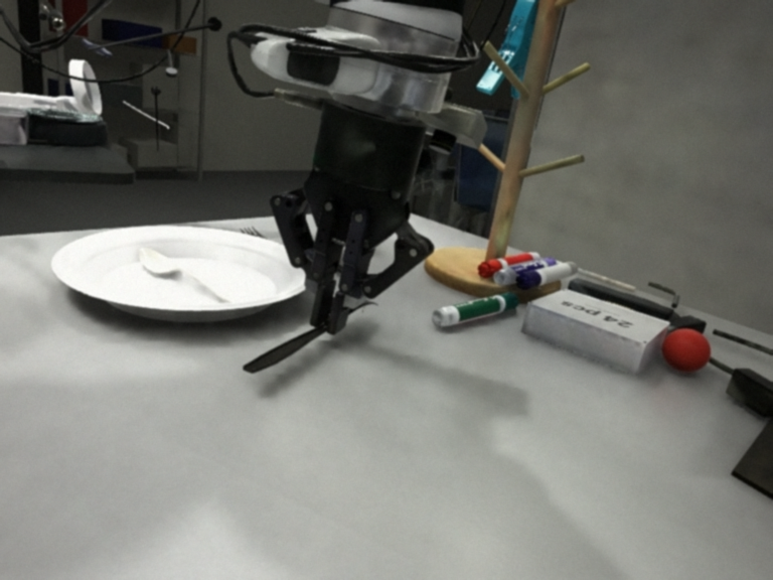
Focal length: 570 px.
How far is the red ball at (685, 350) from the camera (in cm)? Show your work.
Physical span ≈ 3.8 cm
Endpoints: (685, 329), (685, 372)
Span in pixels = 372 - 329 = 43 px
Depth = focal length · physical span / span in pixels = 570 · 3.8 / 43 = 50.4 cm
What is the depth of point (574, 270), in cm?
70.5
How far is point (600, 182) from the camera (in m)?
1.33
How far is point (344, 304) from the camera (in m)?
0.45
